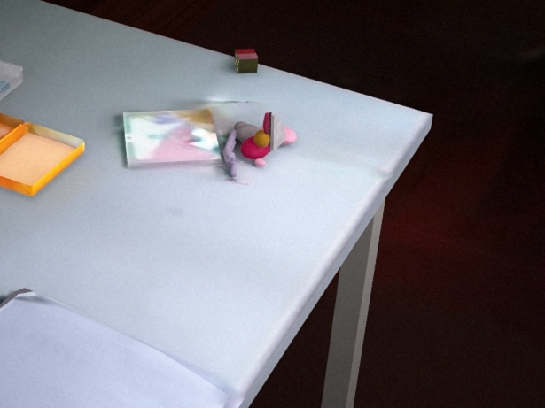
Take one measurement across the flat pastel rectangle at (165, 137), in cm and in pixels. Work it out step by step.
True size ≈ 12.6 cm
Endpoints: (125, 139), (216, 135)
Apparent size = √((216 - 125)² + (139 - 135)²) = 91 px
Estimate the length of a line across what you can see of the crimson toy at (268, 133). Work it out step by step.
True size ≈ 6.9 cm
Endpoints: (249, 159), (280, 119)
Apparent size = √((280 - 249)² + (159 - 119)²) = 51 px
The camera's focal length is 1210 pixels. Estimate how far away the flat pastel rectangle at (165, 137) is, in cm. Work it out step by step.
Depth = focal length · true size / apparent size = 1210 · 12.6 / 91 = 167.5 cm
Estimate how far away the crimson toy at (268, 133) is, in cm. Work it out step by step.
Depth = focal length · true size / apparent size = 1210 · 6.9 / 51 = 163.7 cm
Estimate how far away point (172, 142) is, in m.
1.68
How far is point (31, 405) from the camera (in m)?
1.24
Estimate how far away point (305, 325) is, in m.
2.52
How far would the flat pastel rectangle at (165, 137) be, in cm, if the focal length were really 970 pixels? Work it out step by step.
Depth = focal length · true size / apparent size = 970 · 12.6 / 91 = 134.3 cm
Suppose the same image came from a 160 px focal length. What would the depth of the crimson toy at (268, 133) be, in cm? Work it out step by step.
Depth = focal length · true size / apparent size = 160 · 6.9 / 51 = 21.6 cm
